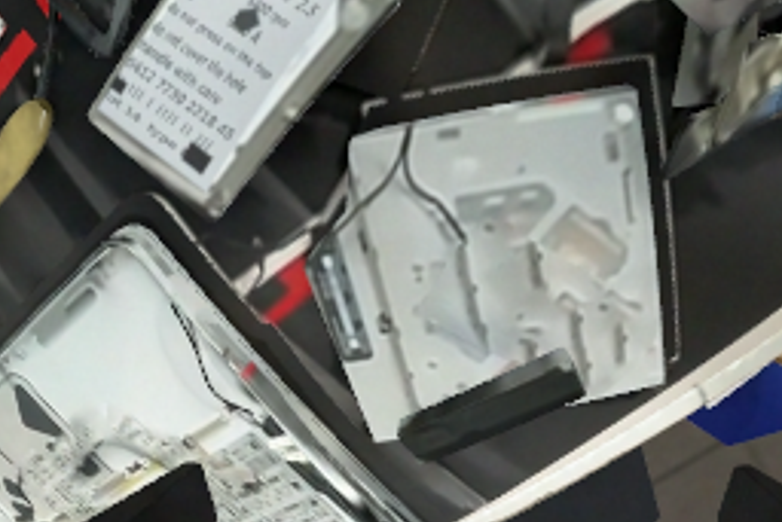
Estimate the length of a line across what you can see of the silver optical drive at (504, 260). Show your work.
Physical span: about 13.1 cm
Edges: (314, 298), (653, 231)
Span in the image = sqrt((653 - 314)^2 + (298 - 231)^2) = 346 px
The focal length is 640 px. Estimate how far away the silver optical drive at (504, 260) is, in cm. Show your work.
Distance from the camera = focal length * physical span / span in the image = 640 * 13.1 / 346 = 24.2 cm
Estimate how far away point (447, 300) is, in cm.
24.3
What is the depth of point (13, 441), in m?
0.275
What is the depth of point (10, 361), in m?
0.253
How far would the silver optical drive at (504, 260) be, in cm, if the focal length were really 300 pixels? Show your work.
Distance from the camera = focal length * physical span / span in the image = 300 * 13.1 / 346 = 11.4 cm
